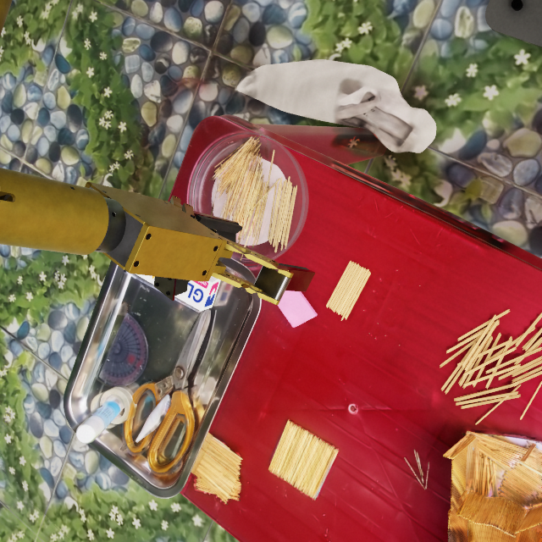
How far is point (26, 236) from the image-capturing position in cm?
47.7

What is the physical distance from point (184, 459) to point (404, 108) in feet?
2.09

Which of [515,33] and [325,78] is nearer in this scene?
[515,33]

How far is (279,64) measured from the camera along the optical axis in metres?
1.29

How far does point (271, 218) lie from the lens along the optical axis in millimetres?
784

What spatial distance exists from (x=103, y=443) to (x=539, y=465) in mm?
521

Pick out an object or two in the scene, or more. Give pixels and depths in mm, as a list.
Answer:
- square toothpick panel [304,461]: 783 mm
- white cloth bag [369,102]: 1164 mm
- orange handled scissors [183,374]: 850 mm
- clear round container [206,172]: 825 mm
- semicircular protractor [124,357]: 898 mm

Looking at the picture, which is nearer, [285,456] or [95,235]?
[95,235]

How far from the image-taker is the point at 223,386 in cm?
80.5

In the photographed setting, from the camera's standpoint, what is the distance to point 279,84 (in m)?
1.29

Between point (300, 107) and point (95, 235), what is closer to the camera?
point (95, 235)

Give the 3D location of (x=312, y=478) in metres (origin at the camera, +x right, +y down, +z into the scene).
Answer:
(0.045, 0.225, 0.780)

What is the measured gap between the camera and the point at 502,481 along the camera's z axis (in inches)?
26.62

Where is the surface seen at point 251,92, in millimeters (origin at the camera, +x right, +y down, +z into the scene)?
(-35, -330, 1331)

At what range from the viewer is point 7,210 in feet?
1.49

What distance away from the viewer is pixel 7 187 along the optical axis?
45.6cm

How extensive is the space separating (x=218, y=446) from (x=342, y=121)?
24.06 inches

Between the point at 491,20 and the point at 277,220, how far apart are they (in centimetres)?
58.7
